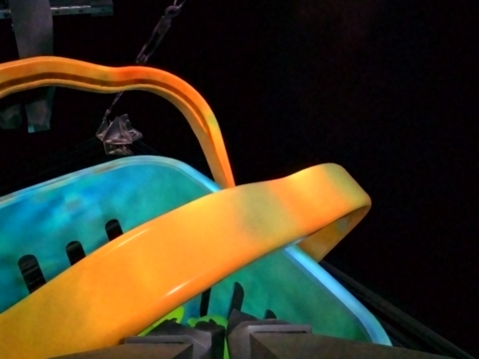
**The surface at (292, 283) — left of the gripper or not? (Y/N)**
N

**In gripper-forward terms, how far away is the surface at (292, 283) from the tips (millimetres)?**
about 107mm

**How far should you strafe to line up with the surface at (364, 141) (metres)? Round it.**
right 0.09m

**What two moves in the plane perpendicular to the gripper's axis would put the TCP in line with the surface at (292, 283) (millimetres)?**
right 33mm, then down 29mm

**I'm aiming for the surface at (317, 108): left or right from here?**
right

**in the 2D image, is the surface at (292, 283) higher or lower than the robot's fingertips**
higher

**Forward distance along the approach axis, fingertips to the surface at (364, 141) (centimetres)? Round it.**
about 18cm

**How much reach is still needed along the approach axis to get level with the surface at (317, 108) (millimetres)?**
about 198mm

